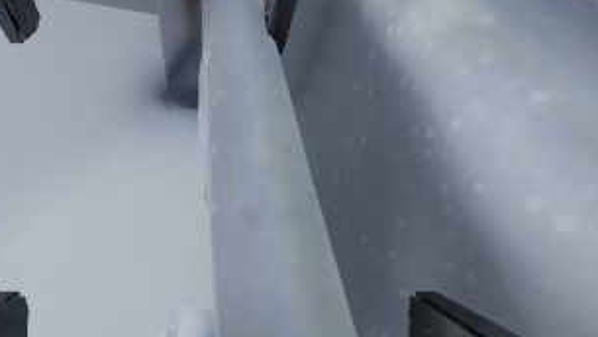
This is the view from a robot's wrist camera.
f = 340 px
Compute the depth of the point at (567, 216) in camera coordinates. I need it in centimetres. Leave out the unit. 8.2
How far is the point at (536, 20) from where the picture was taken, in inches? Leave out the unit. 4.2
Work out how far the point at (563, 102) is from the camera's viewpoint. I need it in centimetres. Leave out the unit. 9.1
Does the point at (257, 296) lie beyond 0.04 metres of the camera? yep
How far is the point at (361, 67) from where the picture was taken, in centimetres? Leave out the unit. 16.1
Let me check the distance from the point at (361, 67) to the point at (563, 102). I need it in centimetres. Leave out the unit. 8.2
